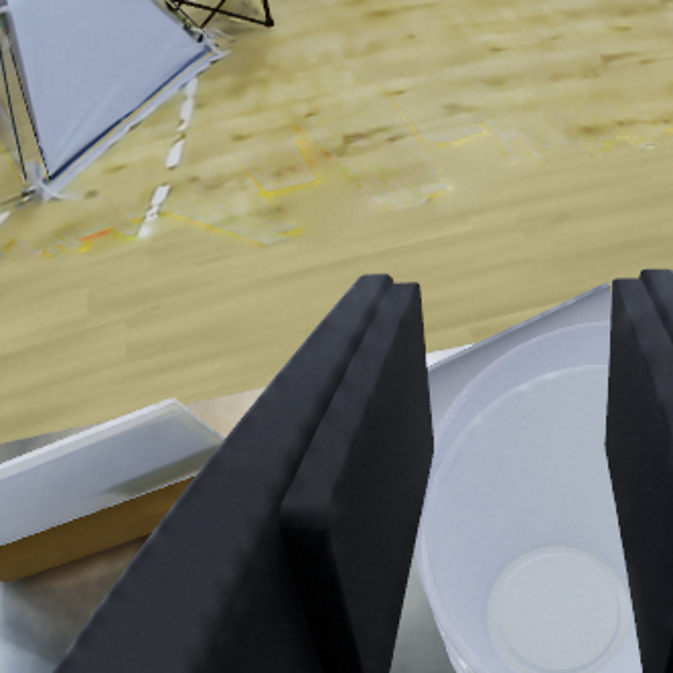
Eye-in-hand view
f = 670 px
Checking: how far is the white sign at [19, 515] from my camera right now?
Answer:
0.379 meters
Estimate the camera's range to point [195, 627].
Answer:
0.030 meters
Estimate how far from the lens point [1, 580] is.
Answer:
0.429 meters
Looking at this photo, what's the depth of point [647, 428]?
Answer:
0.047 meters
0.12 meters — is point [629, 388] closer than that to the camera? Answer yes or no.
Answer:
Yes
